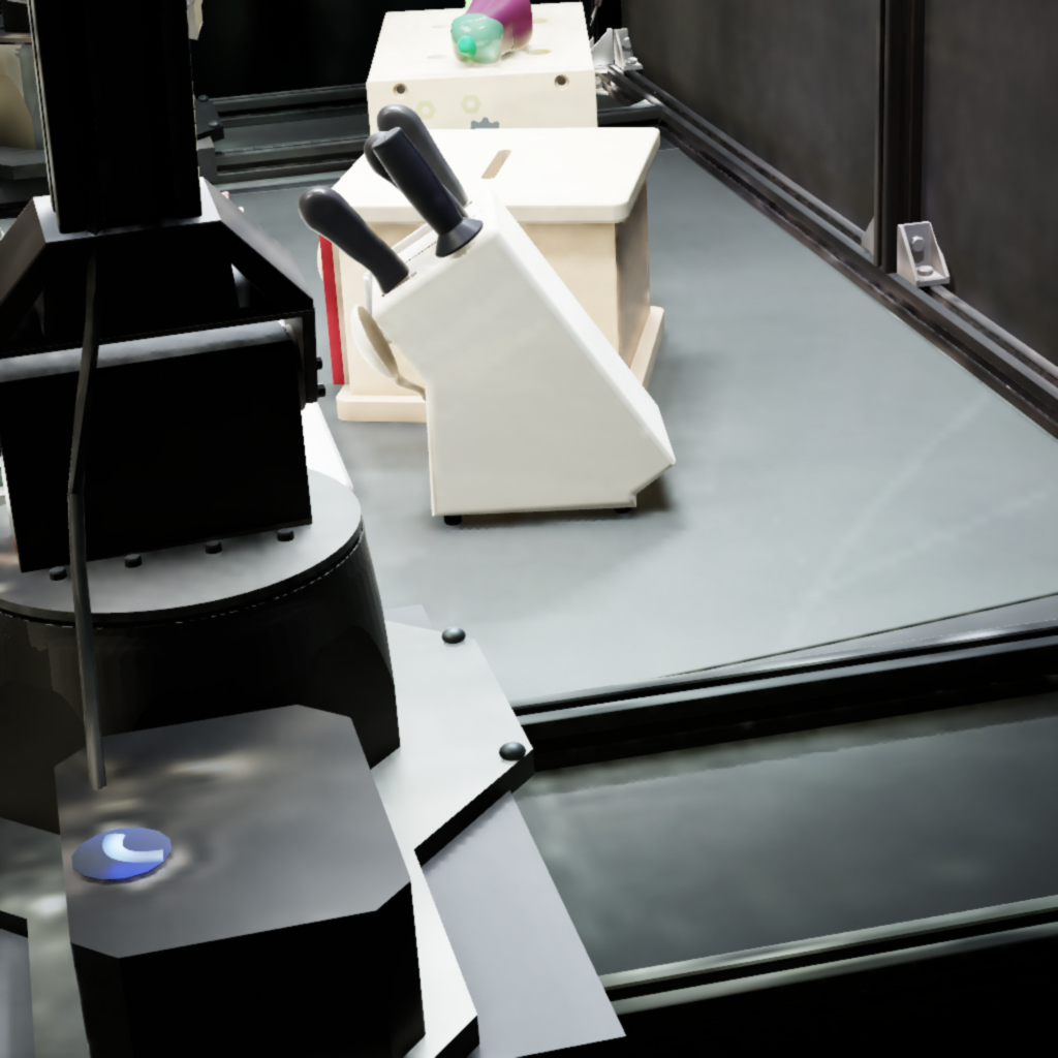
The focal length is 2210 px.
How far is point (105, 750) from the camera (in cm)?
60.8
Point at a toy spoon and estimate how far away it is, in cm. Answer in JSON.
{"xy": [373, 336], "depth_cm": 95.6}
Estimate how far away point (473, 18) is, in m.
1.234
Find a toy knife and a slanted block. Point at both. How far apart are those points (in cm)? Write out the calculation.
Toy knife: at (348, 227), depth ~ 91.4 cm
Slanted block: at (504, 442), depth ~ 94.9 cm
Gap across the image ~ 10.9 cm
Depth gap = 94.9 - 91.4 = 3.5 cm
Straight-line distance = sqrt(gap across the image**2 + depth gap**2) = sqrt(10.9**2 + 3.5**2) = 11.4 cm
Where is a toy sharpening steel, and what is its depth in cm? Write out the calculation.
Location: (419, 190)
Opposite edges: (374, 142), (465, 245)
Size in the image = sqrt((465 - 374)**2 + (245 - 142)**2) = 137 px
Physical size ~ 5.6 cm
Depth = focal length * physical size / size in the image = 2210 * 5.6 / 137 = 90.3 cm
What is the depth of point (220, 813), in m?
0.572
